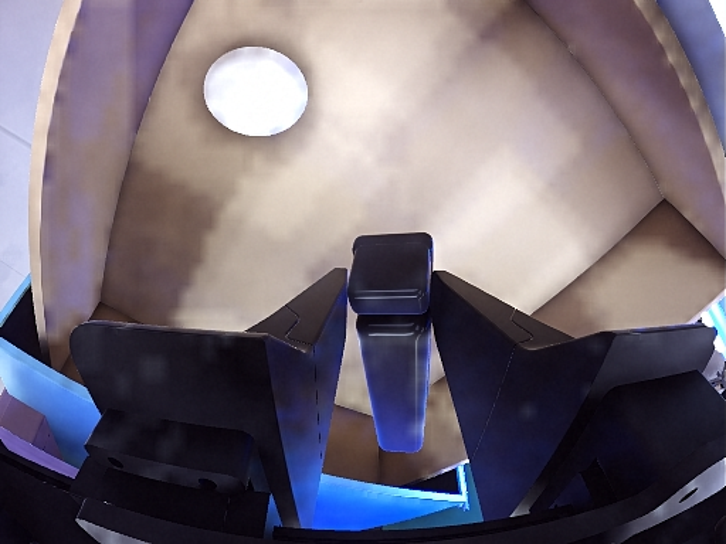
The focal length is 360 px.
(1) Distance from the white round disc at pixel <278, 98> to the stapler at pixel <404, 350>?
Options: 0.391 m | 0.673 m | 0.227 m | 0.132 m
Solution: 0.132 m
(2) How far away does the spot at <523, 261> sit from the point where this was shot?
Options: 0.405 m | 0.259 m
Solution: 0.259 m
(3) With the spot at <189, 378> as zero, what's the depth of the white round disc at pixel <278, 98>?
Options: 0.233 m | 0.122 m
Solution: 0.122 m
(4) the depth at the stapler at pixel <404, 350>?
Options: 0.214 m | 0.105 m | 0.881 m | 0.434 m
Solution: 0.105 m
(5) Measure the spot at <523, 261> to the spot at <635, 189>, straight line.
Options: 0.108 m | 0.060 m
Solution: 0.108 m
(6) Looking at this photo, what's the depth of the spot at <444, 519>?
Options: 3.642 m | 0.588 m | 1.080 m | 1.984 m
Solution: 0.588 m
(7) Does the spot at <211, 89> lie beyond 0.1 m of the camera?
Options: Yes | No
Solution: Yes
